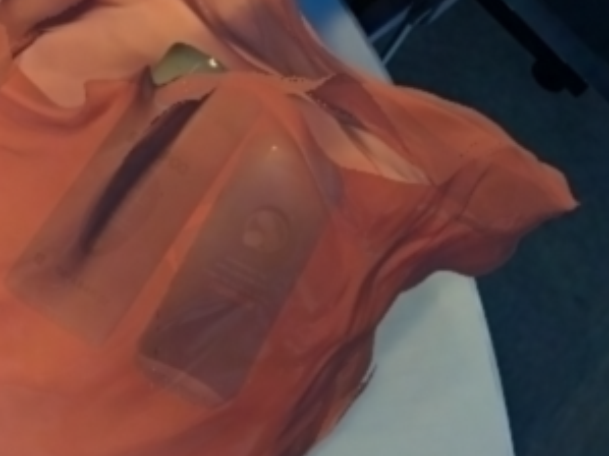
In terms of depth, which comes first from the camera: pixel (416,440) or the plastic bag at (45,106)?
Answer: Measured from the camera, the closer of pixel (416,440) and the plastic bag at (45,106) is the plastic bag at (45,106).
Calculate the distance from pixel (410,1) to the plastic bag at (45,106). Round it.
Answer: Going straight from pixel (410,1) to the plastic bag at (45,106) covers 38 centimeters.
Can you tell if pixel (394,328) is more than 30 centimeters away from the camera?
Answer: Yep.
